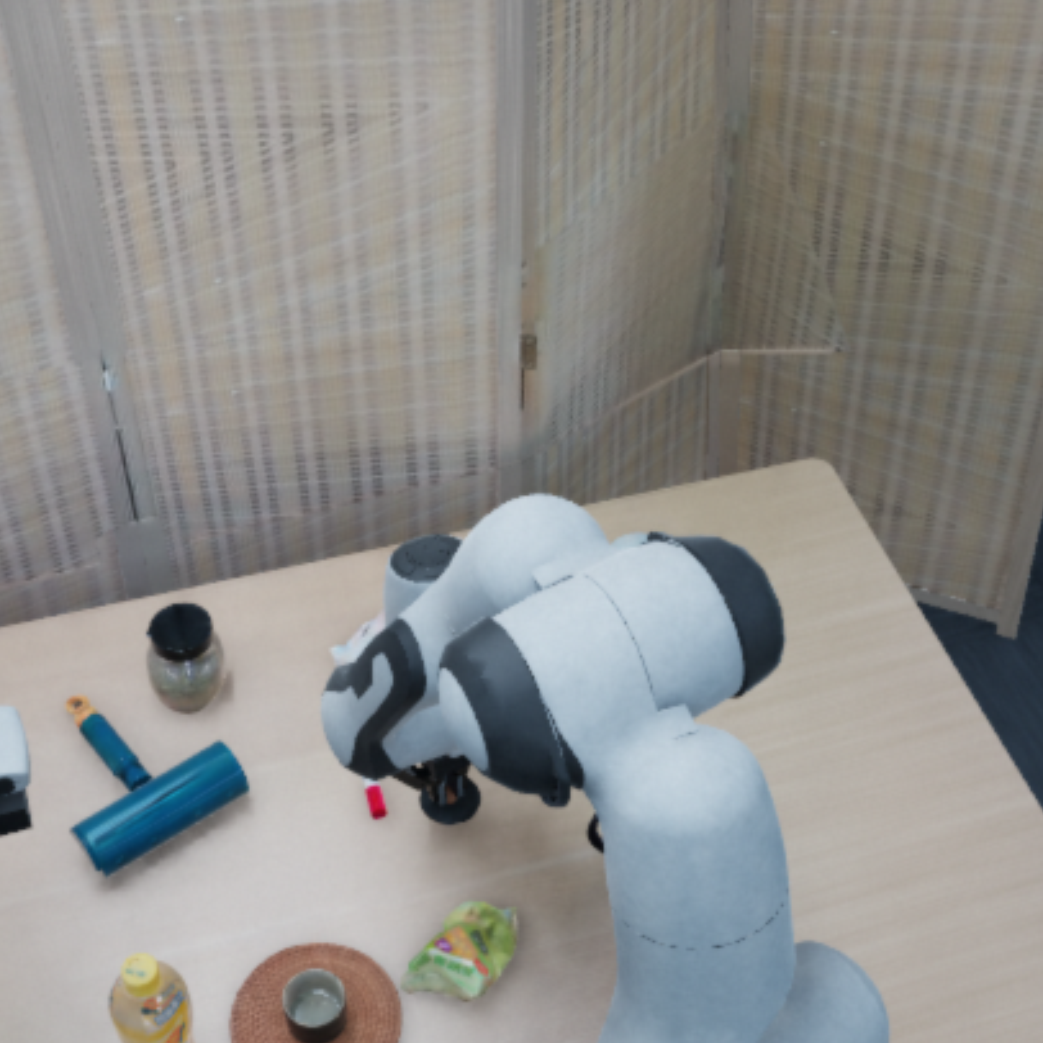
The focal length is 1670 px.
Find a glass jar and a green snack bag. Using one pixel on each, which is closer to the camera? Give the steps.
Glass jar: pixel (183, 687), depth ≈ 177.3 cm
Green snack bag: pixel (468, 949), depth ≈ 155.8 cm
Compare the depths: 155.8 < 177.3
Closer: green snack bag
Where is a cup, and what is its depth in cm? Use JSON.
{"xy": [314, 1010], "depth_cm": 154.9}
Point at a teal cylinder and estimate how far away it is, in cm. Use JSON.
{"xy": [168, 807], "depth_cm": 166.1}
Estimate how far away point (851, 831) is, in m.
1.671
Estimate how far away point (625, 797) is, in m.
0.968
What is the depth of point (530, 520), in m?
1.072
